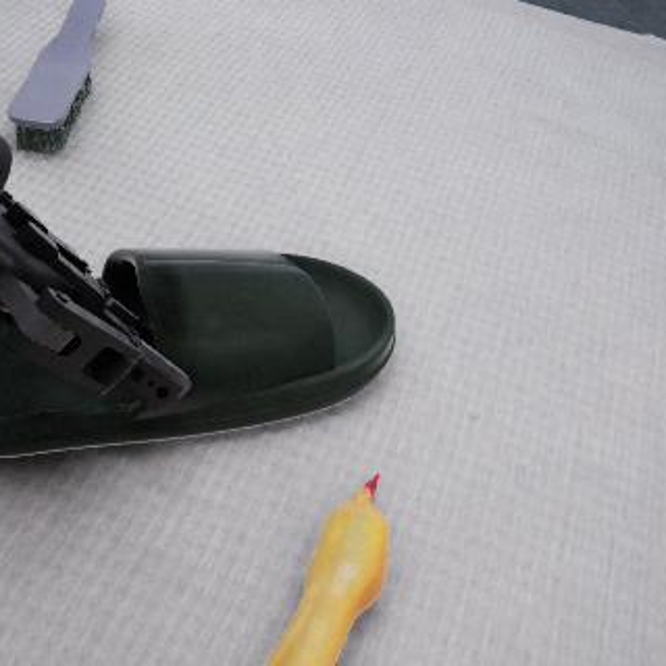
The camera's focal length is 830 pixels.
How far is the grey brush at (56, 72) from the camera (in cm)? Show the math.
True size ≈ 4.6 cm
Opposite edges: (35, 62), (91, 90)
Size in pixels = sqrt((91 - 35)^2 + (90 - 62)^2) = 63 px
Distance = focal length * true size / size in pixels = 830 * 4.6 / 63 = 60.6 cm
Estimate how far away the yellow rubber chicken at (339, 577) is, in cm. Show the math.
True size ≈ 3.5 cm
Opposite edges: (308, 564), (378, 594)
Size in pixels = sqrt((378 - 308)^2 + (594 - 564)^2) = 76 px
Distance = focal length * true size / size in pixels = 830 * 3.5 / 76 = 38.2 cm
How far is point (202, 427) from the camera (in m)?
0.44
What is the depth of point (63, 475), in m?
0.42
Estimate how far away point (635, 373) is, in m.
0.52
